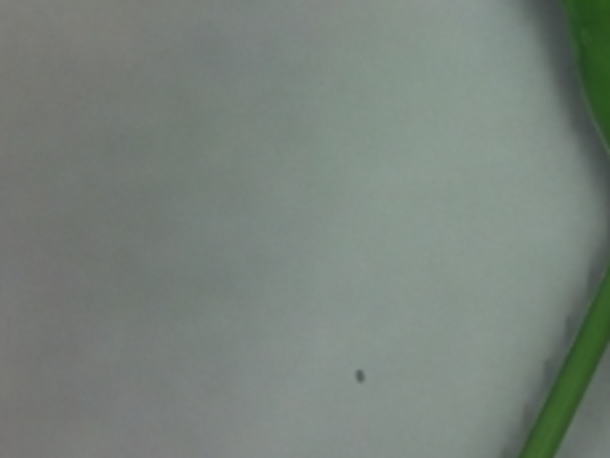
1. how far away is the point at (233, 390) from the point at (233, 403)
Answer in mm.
2 millimetres
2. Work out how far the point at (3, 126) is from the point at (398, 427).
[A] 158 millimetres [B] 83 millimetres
[B] 83 millimetres
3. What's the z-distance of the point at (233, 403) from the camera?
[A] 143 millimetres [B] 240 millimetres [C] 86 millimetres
[B] 240 millimetres
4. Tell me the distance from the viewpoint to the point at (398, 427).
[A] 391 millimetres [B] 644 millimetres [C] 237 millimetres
[C] 237 millimetres
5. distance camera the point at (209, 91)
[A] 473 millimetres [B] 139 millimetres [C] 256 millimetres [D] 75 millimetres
[C] 256 millimetres
